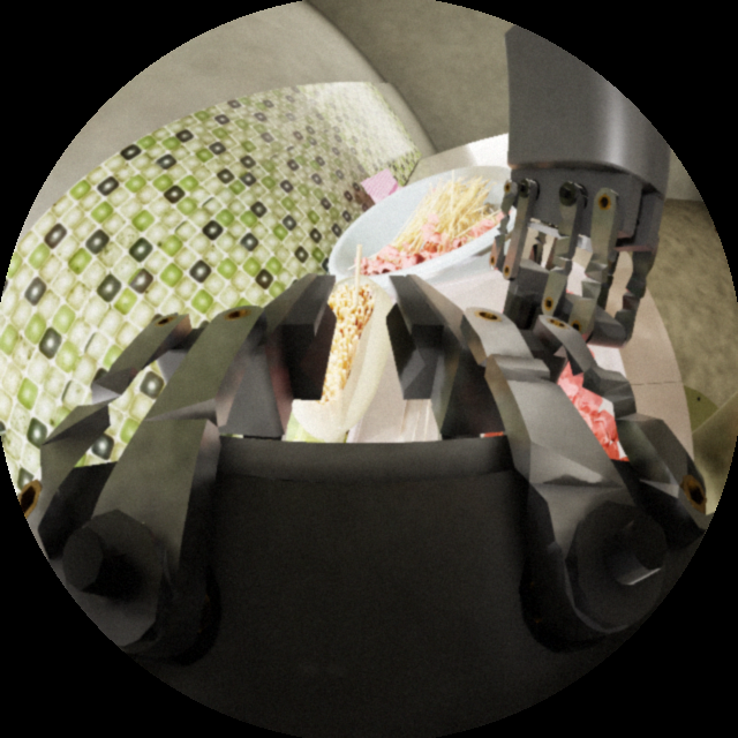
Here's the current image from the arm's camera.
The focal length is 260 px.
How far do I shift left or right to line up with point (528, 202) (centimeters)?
7.9 cm to the right

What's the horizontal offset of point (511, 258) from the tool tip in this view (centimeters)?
7.9 cm to the right

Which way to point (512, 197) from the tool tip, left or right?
Right

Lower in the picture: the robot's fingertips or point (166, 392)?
Point (166, 392)

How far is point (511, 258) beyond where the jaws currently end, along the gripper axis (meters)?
Roughly 0.020 m

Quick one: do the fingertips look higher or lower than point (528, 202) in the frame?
Lower

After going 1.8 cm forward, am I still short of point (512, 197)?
Yes

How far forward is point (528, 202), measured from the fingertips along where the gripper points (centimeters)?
Roughly 1.0 cm

